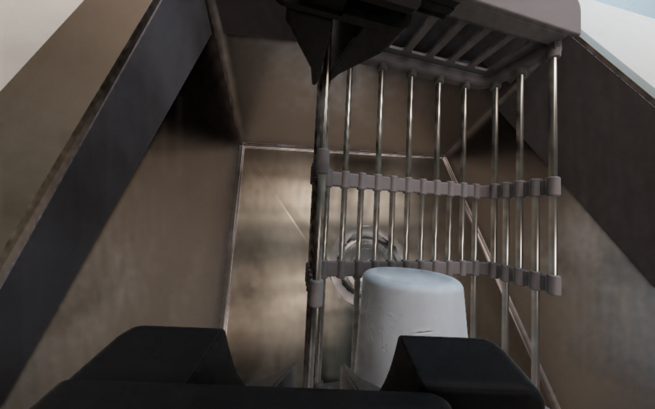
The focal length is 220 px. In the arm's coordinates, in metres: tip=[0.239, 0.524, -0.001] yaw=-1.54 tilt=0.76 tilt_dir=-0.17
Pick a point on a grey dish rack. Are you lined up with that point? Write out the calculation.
Grey dish rack: pixel (529, 23)
Spot straight below the gripper: (313, 364)
Error right in the picture ≈ 0.145 m
Error up in the picture ≈ 0.245 m
Picture right, in the arm's axes = (cos(yaw), sin(yaw)) = (cos(-1.54), sin(-1.54)) = (0.031, -1.000)
Picture up, in the arm's axes = (-sin(yaw), cos(yaw)) = (1.000, 0.031)
Move = error right × picture right + error up × picture up = 0.145 × (0.031, -1.000) + 0.245 × (1.000, 0.031) = (0.249, -0.137) m
Goal = tip + move = (0.239, 0.524) + (0.249, -0.137) = (0.488, 0.387) m
Length of the move = √(0.249² + (-0.137)²) = 0.284 m
Lined up (within 0.02 m)? 0.284 ≥ 0.02, so no
